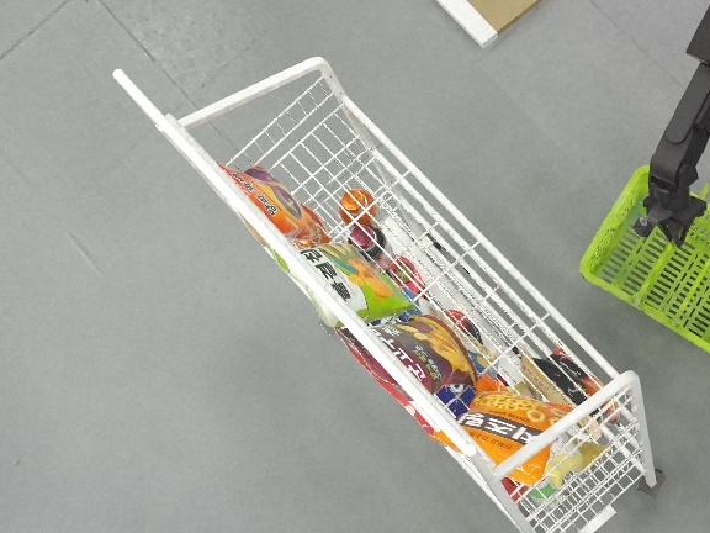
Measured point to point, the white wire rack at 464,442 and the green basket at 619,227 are 1.55 metres apart.
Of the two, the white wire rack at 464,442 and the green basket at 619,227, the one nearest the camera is the white wire rack.
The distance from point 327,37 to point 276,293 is 0.60 metres.
